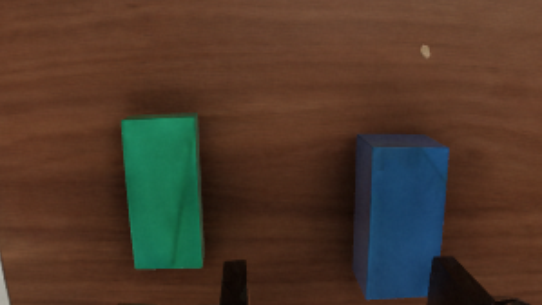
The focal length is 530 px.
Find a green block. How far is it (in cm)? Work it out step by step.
Position in the image: (153, 226)
Edge pixels: (159, 114), (166, 268)
Size in pixels = √((166 − 159)² + (268 − 114)²) = 154 px
Physical size ≈ 6.1 cm
Distance from the camera = focal length × physical size ÷ size in pixels = 530 × 6.1 ÷ 154 = 21.0 cm
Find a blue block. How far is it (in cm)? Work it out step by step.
Position in the image: (394, 189)
Edge pixels: (397, 297), (402, 134)
Size in pixels = √((402 − 397)² + (297 − 134)²) = 163 px
Physical size ≈ 6.3 cm
Distance from the camera = focal length × physical size ÷ size in pixels = 530 × 6.3 ÷ 163 = 20.5 cm
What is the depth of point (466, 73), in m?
0.20
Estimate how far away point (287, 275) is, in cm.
22.9
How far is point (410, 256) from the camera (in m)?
0.20
